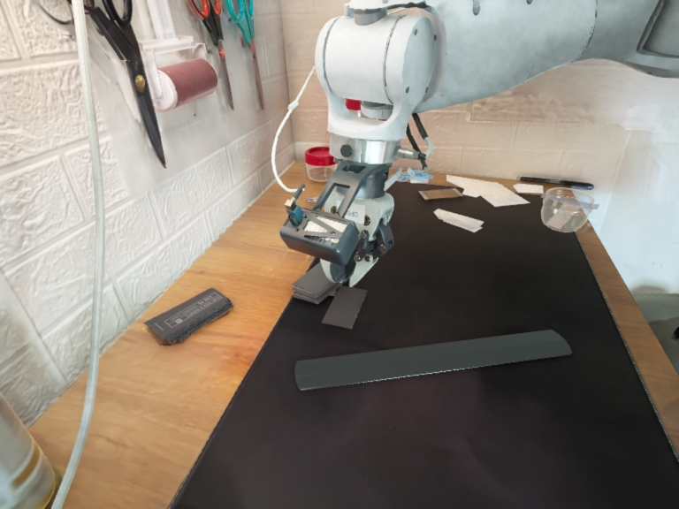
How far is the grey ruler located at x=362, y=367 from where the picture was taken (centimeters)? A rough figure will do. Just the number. 42
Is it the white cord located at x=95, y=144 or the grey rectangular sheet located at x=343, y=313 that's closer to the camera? white cord
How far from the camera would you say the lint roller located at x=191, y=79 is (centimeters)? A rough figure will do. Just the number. 48
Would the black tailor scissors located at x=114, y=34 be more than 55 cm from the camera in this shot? no
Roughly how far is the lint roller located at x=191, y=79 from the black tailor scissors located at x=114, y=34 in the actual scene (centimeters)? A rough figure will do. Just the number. 10
